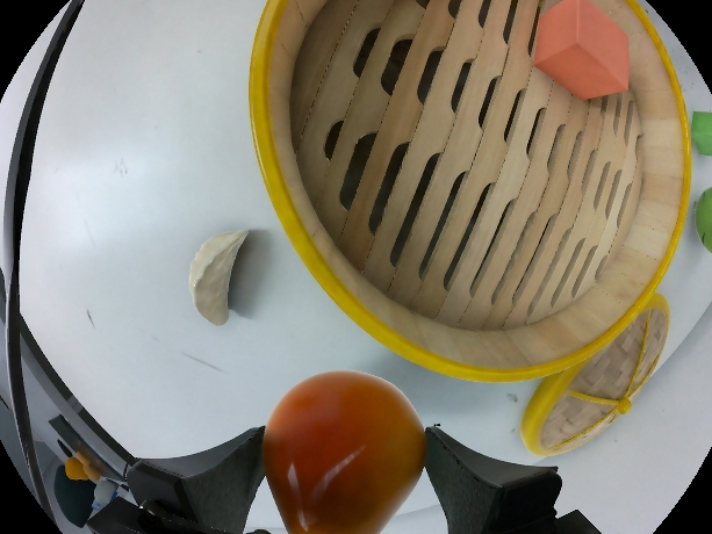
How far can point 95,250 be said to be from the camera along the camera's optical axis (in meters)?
0.144

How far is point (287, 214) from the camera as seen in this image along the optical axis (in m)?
0.072

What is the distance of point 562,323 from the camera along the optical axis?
11.8 centimetres

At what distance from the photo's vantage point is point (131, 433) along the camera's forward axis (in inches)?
8.94

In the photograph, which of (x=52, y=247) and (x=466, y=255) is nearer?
(x=466, y=255)

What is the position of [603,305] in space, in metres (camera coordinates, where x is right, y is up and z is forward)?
(0.138, -0.021, 0.106)

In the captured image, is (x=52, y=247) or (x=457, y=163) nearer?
(x=457, y=163)

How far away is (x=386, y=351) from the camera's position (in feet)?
0.547

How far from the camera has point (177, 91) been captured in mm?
112

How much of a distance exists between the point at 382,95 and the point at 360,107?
0.010 meters

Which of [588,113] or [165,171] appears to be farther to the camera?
[165,171]

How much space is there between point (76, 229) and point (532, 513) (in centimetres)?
31.3

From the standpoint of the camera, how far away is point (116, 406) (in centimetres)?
20.8

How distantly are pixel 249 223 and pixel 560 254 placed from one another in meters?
0.170

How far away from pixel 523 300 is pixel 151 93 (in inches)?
9.81

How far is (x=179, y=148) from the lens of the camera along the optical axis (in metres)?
0.124

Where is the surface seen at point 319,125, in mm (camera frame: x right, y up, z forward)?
(-14, 56, 99)
